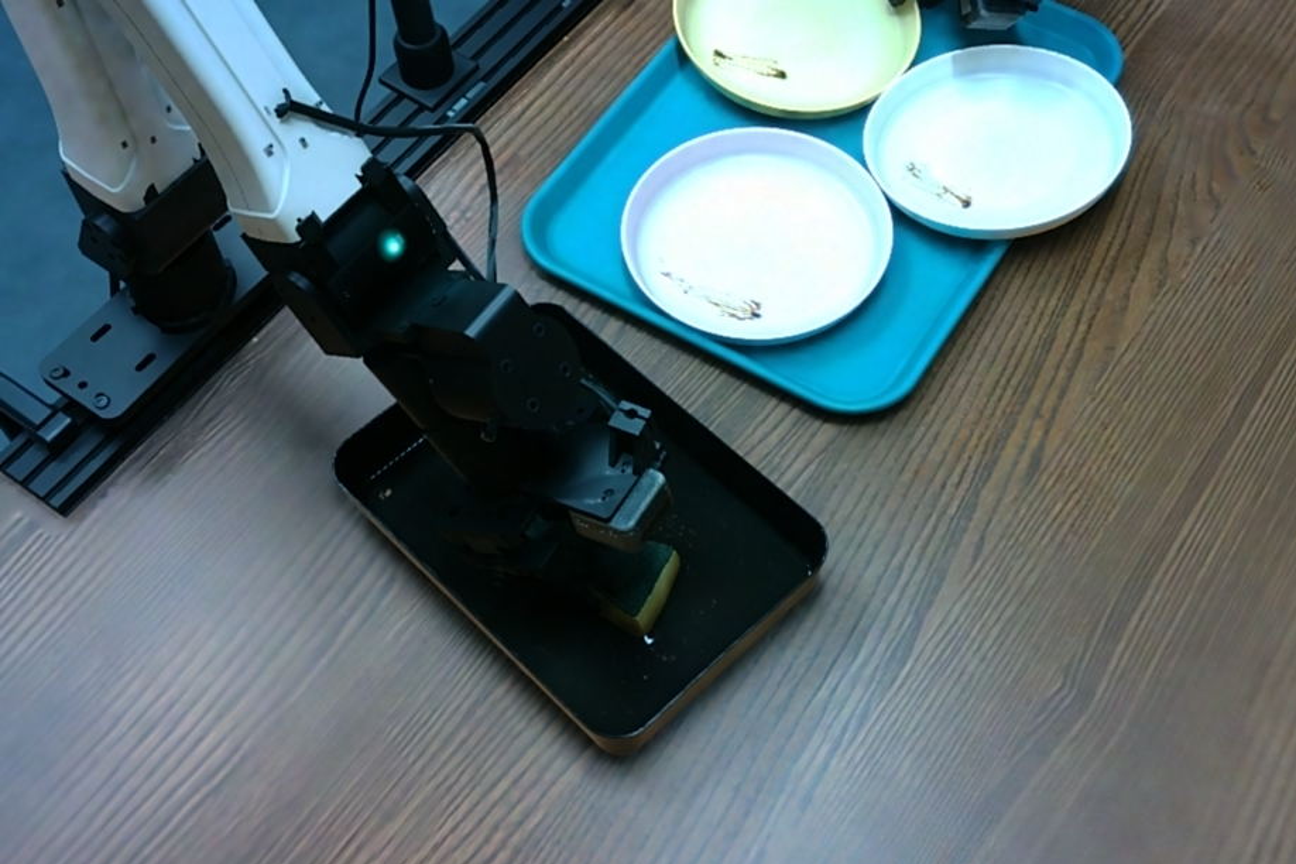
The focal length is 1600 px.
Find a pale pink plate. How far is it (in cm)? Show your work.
Pixel: (799, 239)
Edge pixels: (621, 237), (891, 237)
Apparent span = 891 - 621 = 270 px
Physical span ≈ 18.5 cm
Distance = focal length × physical span / apparent span = 1600 × 18.5 / 270 = 109.6 cm
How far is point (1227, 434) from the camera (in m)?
1.029
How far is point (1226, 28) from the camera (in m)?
1.220
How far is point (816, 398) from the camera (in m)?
1.023
